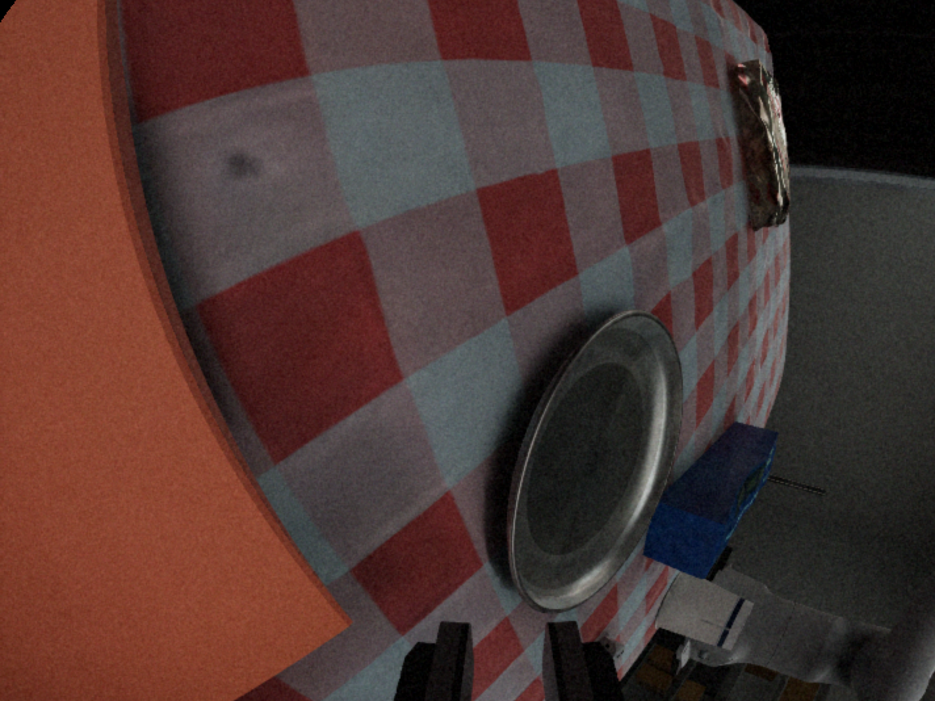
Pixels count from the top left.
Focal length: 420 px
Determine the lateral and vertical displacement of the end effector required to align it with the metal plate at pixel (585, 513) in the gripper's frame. right by 1.5 inches, down by 1.1 inches
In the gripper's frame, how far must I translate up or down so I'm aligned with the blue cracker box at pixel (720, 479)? down by 2.4 inches
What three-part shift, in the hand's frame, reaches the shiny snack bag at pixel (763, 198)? right by 9.1 inches, up by 6.3 inches, forward by 10.7 inches
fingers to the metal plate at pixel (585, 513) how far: about 4.6 inches
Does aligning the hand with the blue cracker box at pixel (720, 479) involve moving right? yep
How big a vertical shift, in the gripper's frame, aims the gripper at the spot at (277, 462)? up by 1.8 inches
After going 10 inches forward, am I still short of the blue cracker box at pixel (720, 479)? nope
